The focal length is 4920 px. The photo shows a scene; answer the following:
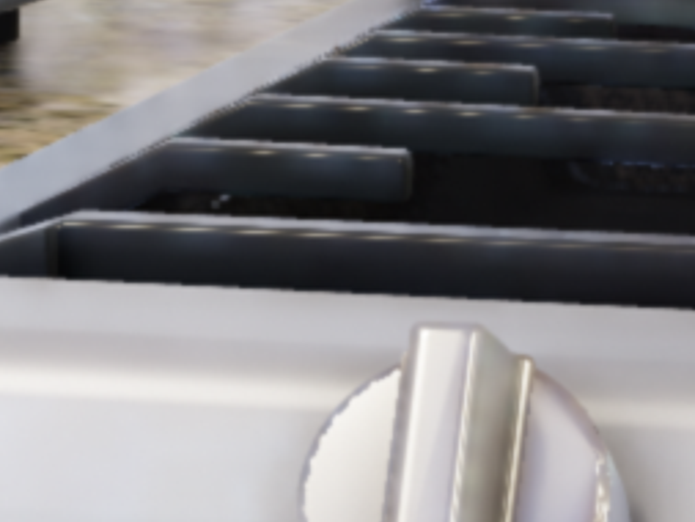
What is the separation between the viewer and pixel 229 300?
74.8 centimetres

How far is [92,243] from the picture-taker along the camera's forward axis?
2.555ft

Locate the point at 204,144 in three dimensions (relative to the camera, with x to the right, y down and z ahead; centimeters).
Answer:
(-2.4, -2.0, 83.6)

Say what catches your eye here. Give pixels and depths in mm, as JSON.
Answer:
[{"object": "stove grate", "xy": [292, 89], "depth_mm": 951}]

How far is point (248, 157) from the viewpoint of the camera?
83.4 centimetres

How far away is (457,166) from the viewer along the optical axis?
1103 millimetres

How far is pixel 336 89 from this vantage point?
950 mm

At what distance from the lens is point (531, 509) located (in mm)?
675

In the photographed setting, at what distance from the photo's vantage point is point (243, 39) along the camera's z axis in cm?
124.6

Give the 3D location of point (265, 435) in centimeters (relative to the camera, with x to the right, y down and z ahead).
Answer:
(-1.2, 2.5, 70.4)

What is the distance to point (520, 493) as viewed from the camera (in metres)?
0.676

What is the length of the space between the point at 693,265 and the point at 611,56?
0.228 m
